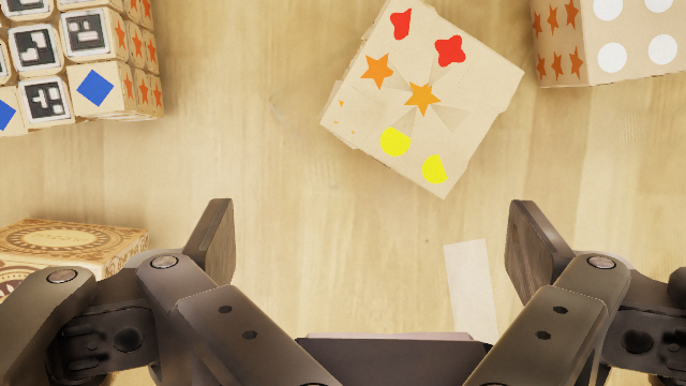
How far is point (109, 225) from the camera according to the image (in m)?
0.281

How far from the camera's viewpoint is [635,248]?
0.288 m

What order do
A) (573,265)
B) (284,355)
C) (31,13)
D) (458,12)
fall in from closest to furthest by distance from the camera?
(284,355), (573,265), (31,13), (458,12)

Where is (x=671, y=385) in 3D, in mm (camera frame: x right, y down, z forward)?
(67, 39, 122)

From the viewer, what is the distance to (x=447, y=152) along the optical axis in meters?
0.221

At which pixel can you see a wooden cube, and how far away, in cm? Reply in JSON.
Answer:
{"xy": [432, 133], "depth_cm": 22.1}

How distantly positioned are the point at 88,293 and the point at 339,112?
123 mm

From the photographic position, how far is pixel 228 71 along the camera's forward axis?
10.65 inches

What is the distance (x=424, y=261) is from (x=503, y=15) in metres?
0.118

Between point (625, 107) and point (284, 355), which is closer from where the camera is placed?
point (284, 355)

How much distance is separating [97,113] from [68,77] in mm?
16

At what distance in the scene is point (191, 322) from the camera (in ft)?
0.321

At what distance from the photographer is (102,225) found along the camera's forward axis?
0.913 feet

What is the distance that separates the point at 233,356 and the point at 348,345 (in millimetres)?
23

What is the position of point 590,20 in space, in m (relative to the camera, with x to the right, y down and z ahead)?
(0.089, -0.062, 0.216)

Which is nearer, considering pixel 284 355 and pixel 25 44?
pixel 284 355

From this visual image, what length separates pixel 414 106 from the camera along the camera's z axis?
0.219 m

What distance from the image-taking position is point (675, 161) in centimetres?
28.1
